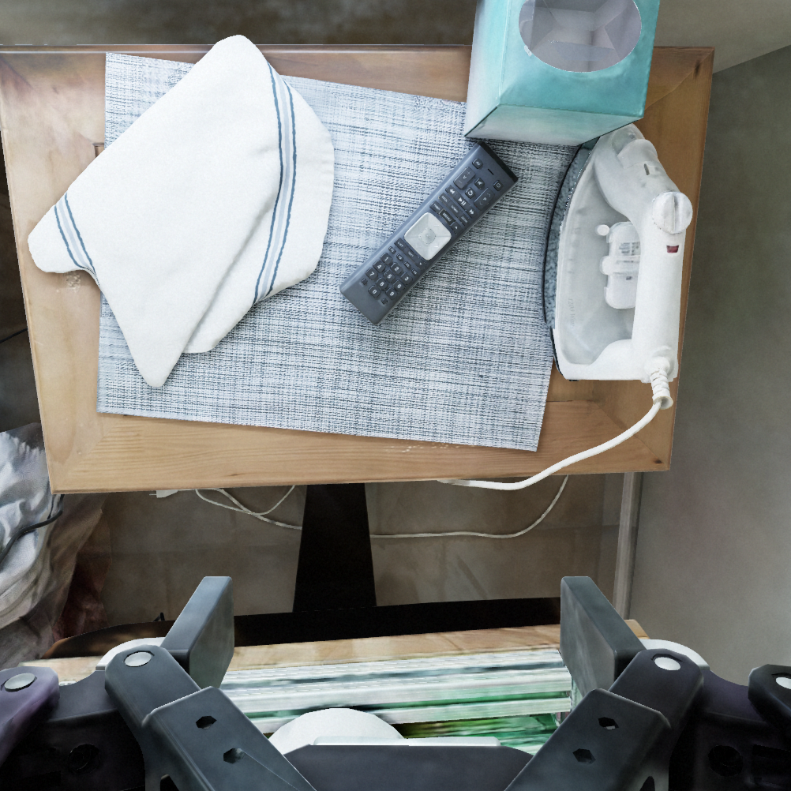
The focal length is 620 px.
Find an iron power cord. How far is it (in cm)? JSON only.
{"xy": [575, 457], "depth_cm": 51.8}
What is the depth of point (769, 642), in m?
0.908
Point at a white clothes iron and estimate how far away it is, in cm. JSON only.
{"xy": [593, 215], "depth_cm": 55.2}
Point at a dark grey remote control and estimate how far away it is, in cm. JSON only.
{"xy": [417, 250], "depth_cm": 56.7}
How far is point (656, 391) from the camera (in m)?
0.475
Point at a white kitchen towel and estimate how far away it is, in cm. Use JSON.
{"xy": [201, 196], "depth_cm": 56.3}
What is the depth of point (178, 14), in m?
0.711
